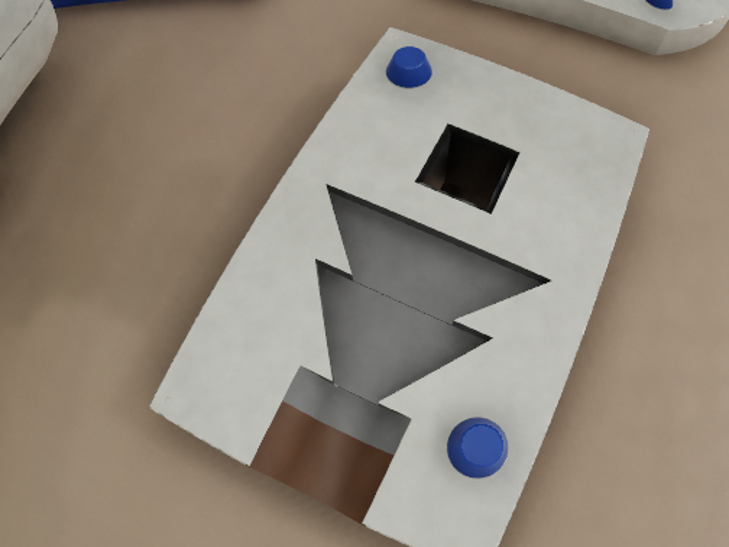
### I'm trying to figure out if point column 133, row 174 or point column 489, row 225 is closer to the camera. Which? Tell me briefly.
Point column 489, row 225 is nearer the lens.

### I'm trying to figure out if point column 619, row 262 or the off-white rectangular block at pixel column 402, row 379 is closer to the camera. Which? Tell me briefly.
The off-white rectangular block at pixel column 402, row 379 is nearer the lens.

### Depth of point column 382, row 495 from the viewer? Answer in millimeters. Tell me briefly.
Looks like 87 mm.

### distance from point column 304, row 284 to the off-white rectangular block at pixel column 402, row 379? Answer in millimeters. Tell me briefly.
Around 25 mm.

